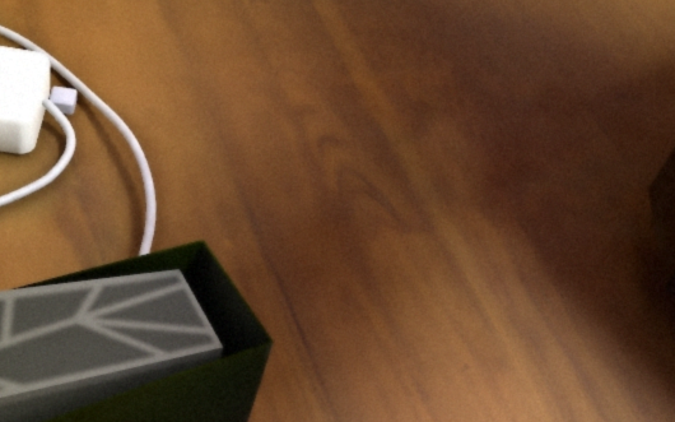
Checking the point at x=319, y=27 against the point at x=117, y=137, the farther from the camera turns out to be the point at x=319, y=27.
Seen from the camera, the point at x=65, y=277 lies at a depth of 12.6 inches.
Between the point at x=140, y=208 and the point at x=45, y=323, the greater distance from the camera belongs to the point at x=140, y=208.
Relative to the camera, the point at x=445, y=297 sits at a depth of 24.8 inches.
